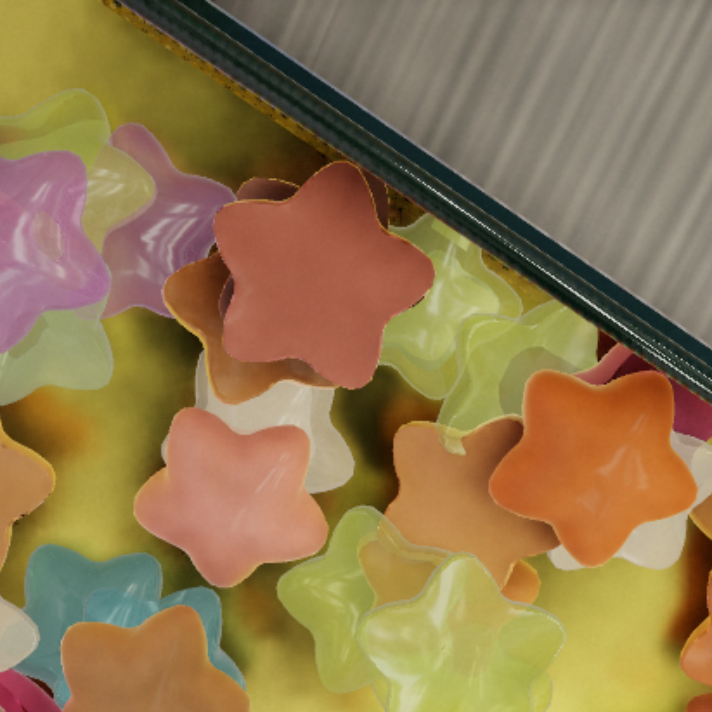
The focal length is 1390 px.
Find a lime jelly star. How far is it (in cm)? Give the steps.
Position in the image: (470, 683)
Endpoints: (362, 649), (559, 652)
Apparent size = sqrt((559 - 362)**2 + (652 - 649)**2) = 197 px
True size ~ 1.9 cm
Depth = focal length * true size / apparent size = 1390 * 1.9 / 197 = 13.4 cm
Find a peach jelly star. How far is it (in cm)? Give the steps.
Position in the image: (161, 667)
Endpoints: (71, 692), (250, 707)
Apparent size = sqrt((250 - 71)**2 + (707 - 692)**2) = 180 px
True size ~ 1.8 cm
Depth = focal length * true size / apparent size = 1390 * 1.8 / 180 = 13.9 cm
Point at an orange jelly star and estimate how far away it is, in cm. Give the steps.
Position in the image: (570, 470)
Endpoints: (497, 467), (689, 470)
Apparent size = sqrt((689 - 497)**2 + (470 - 467)**2) = 192 px
True size ~ 1.8 cm
Depth = focal length * true size / apparent size = 1390 * 1.8 / 192 = 13.0 cm
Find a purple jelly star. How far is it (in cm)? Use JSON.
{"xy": [40, 258], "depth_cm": 12.5}
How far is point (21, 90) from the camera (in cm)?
13.9
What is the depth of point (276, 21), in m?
0.14
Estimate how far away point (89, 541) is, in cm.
15.2
